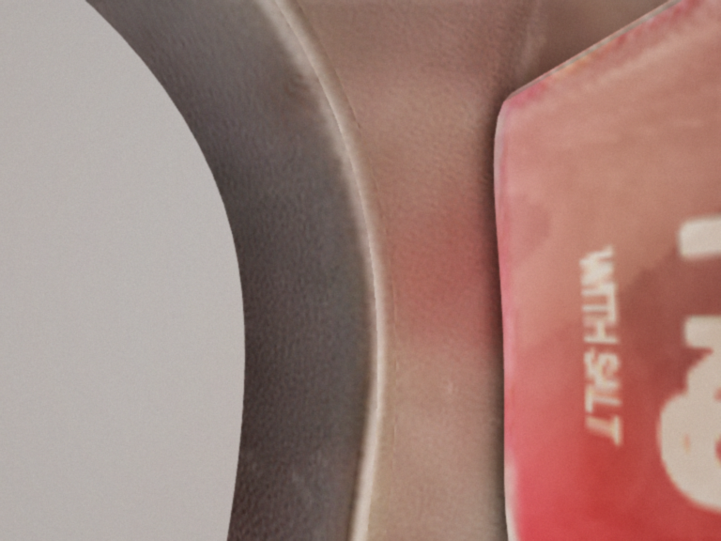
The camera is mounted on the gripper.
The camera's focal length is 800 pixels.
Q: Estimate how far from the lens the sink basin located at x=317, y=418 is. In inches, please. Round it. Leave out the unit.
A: 6
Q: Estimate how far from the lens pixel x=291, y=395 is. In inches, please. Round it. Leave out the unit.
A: 7
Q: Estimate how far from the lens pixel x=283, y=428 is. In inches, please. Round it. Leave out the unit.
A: 7
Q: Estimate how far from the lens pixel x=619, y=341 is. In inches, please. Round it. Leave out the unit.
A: 5
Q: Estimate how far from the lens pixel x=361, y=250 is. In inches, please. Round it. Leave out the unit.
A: 6
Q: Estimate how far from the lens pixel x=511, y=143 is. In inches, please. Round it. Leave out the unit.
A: 6
